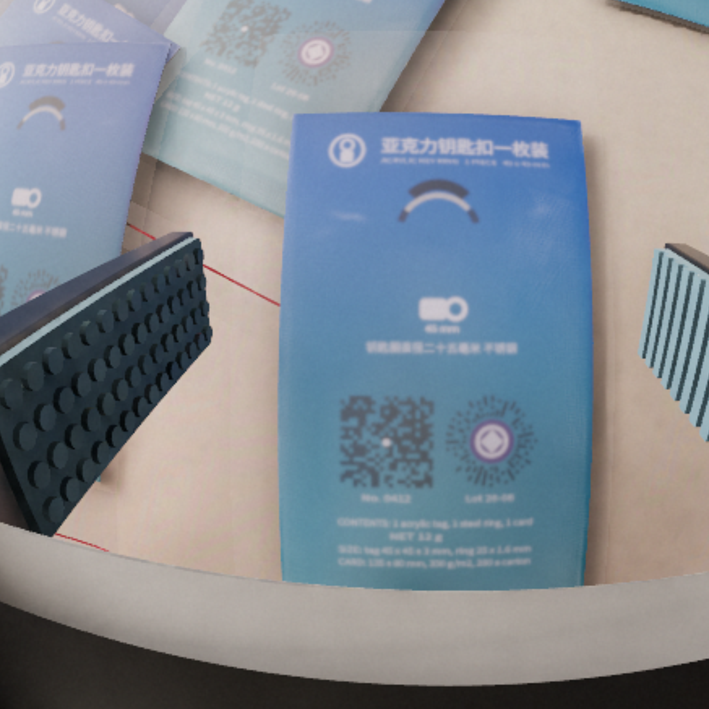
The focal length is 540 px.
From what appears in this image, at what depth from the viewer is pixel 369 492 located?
132mm

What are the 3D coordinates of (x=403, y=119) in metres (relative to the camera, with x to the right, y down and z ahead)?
(0.012, -0.063, 0.133)

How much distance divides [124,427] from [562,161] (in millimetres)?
121

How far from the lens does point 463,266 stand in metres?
0.131

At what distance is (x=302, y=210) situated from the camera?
0.135 metres

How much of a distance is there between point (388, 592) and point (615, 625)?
1.0 cm

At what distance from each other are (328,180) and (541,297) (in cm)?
6.3

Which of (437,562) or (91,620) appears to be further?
(437,562)

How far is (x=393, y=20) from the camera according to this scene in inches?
5.31

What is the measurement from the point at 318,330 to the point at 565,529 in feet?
0.268

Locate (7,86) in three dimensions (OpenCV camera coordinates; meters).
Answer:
(-0.122, -0.086, 0.141)

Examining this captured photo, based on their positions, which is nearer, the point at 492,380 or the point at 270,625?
the point at 270,625

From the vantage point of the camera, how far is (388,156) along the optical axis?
0.437ft

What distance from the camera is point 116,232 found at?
0.472 ft

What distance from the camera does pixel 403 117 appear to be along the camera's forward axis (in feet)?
0.437

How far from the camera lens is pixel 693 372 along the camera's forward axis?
7.2 cm

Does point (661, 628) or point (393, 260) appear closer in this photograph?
point (661, 628)
